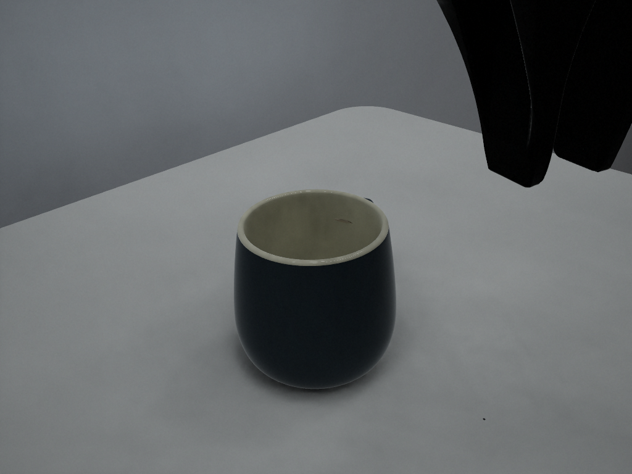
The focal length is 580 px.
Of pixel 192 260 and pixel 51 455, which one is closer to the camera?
pixel 51 455

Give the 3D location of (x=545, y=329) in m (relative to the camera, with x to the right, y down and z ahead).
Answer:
(0.143, 0.057, 0.364)

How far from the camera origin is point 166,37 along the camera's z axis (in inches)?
23.84

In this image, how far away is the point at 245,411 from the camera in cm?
31.2

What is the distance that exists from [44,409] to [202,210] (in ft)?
0.764

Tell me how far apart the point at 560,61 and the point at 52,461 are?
28.2 centimetres

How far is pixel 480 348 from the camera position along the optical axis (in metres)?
0.350

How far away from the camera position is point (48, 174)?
56.6 centimetres

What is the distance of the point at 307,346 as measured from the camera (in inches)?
11.59

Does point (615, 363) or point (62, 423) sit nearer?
point (62, 423)

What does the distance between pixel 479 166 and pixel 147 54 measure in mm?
355

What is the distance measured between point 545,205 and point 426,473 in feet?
0.999

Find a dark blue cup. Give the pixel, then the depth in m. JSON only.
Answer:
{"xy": [328, 333], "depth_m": 0.291}

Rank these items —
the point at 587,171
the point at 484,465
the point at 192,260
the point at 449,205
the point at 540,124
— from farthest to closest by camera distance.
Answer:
the point at 587,171, the point at 449,205, the point at 192,260, the point at 484,465, the point at 540,124

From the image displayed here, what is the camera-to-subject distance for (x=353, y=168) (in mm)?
582

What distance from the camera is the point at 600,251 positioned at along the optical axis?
0.439 metres

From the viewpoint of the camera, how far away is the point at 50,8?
1.693 ft

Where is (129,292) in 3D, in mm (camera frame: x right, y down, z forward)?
(-130, 39, 408)
